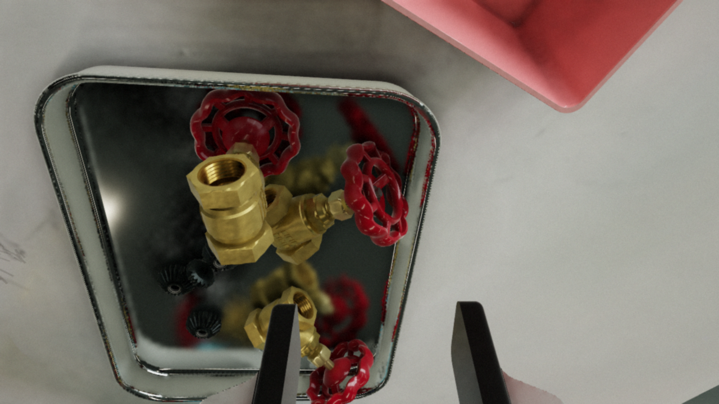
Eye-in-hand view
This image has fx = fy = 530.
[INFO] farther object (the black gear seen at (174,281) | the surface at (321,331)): the surface at (321,331)
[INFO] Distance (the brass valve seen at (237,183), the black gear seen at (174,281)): 0.136 m
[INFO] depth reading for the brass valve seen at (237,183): 0.185 m
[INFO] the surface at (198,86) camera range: 0.214 m
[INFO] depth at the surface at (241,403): 0.116 m
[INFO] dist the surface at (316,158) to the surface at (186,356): 0.178 m
